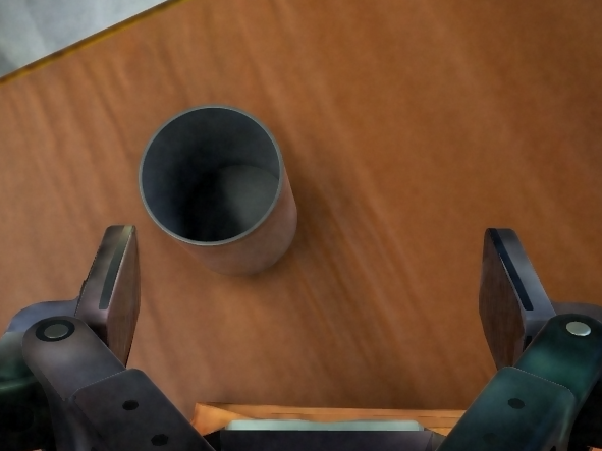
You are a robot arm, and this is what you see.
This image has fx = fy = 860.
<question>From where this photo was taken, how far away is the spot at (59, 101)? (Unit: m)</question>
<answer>0.330 m from the camera.</answer>
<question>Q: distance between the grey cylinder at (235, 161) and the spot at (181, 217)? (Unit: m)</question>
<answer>Approximately 0.028 m.</answer>
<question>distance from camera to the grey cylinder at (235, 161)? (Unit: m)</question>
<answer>Depth: 0.313 m.</answer>
